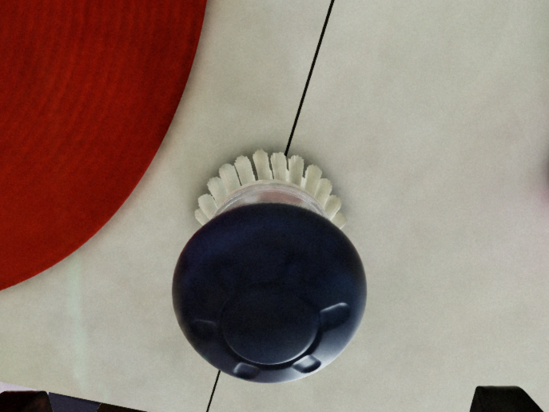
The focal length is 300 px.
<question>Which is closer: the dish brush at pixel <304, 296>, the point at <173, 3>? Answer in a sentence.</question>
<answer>Pretty sure it's the dish brush at pixel <304, 296>.</answer>
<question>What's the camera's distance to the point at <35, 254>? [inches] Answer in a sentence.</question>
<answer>I'd estimate 6.2 inches.</answer>
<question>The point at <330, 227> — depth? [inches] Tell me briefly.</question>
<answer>3.3 inches or so.</answer>
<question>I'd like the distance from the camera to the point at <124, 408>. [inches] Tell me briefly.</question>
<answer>20.6 inches from the camera.</answer>
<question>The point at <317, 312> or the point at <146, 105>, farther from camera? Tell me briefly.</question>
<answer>the point at <146, 105></answer>
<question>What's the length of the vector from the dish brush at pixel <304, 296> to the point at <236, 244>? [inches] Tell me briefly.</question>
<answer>Roughly 0.9 inches in a straight line.</answer>
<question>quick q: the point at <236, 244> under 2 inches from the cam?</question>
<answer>no</answer>
